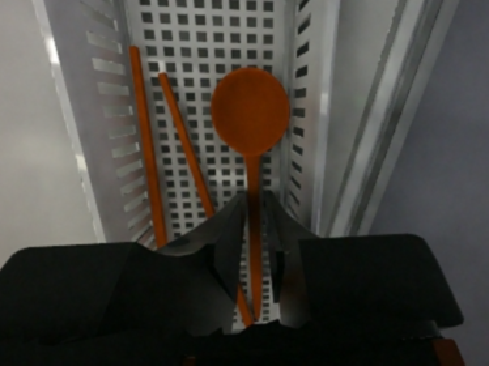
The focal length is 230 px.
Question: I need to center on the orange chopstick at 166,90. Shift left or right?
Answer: Left.

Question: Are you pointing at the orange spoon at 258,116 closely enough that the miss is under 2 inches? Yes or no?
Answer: Yes.

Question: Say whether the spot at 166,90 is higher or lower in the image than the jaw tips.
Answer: Higher.

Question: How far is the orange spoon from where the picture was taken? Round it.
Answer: 5 inches.

